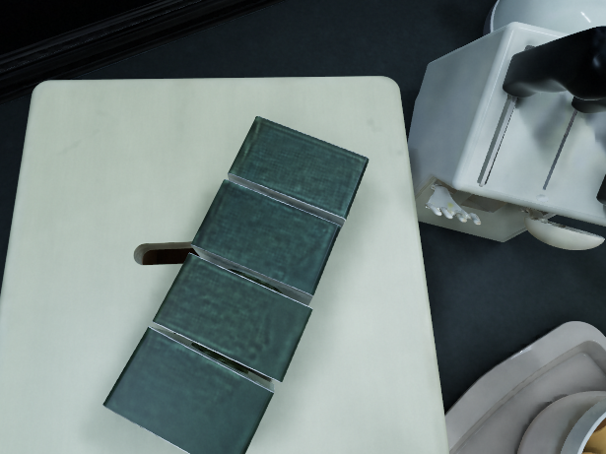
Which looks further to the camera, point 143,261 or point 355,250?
point 143,261

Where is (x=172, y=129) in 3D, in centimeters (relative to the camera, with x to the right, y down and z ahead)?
(-5.1, -3.8, 16.0)

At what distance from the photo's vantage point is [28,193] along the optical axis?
0.149 meters

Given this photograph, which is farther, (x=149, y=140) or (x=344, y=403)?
(x=149, y=140)

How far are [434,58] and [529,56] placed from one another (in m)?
0.189

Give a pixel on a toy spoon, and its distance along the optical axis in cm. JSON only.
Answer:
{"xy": [575, 239], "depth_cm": 16.9}

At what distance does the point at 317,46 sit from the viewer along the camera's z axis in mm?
310

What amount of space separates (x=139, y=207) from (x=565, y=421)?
0.225m

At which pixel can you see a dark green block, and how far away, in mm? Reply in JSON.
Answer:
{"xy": [250, 319], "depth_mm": 104}

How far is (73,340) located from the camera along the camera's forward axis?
5.30 inches

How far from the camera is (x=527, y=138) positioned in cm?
16.2

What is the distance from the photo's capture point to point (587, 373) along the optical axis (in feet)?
0.815

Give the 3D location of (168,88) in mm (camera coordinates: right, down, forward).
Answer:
(-54, -56, 165)

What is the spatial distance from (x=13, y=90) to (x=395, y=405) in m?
0.310

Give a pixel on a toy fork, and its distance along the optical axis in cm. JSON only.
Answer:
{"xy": [438, 199], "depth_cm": 19.8}

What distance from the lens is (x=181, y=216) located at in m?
0.150

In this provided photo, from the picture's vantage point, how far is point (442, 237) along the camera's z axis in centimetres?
27.1

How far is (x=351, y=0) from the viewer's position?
0.324 m

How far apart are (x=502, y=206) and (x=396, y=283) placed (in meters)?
0.110

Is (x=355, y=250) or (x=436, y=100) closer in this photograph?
(x=355, y=250)
